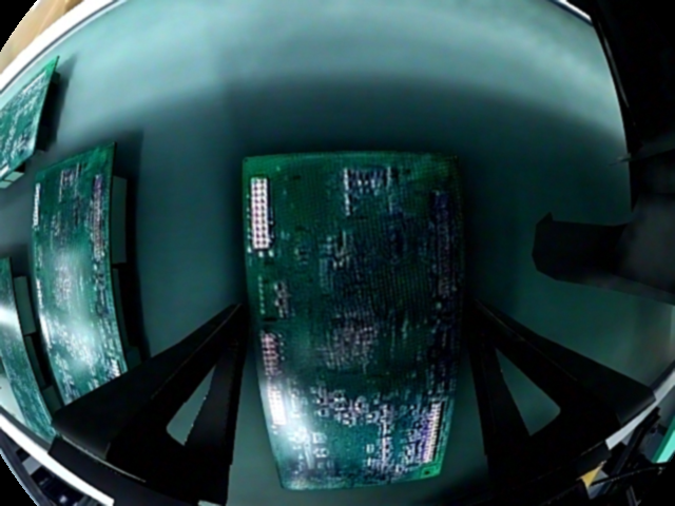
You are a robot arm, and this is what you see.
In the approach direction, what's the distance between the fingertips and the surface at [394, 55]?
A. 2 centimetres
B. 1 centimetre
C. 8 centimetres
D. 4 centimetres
C.
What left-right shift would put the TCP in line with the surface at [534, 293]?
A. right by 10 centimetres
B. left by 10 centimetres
A.
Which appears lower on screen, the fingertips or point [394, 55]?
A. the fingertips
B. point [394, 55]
A.
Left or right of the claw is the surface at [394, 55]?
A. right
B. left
A.
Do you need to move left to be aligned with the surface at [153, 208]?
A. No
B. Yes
B.
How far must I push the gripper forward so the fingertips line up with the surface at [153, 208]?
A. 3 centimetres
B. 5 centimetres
A.
